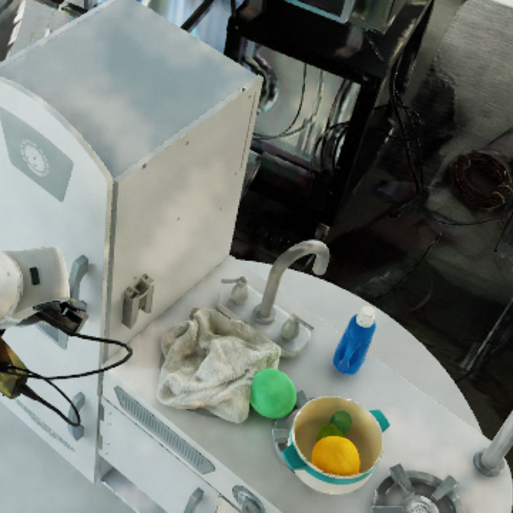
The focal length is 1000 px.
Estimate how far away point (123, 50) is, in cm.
134.9
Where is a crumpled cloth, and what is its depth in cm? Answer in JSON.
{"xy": [194, 358], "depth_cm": 150.3}
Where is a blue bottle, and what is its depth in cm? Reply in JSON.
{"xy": [354, 342], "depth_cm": 144.0}
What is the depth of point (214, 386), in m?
1.417
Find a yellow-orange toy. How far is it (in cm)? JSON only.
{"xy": [344, 455], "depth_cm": 131.1}
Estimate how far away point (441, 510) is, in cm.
137.7
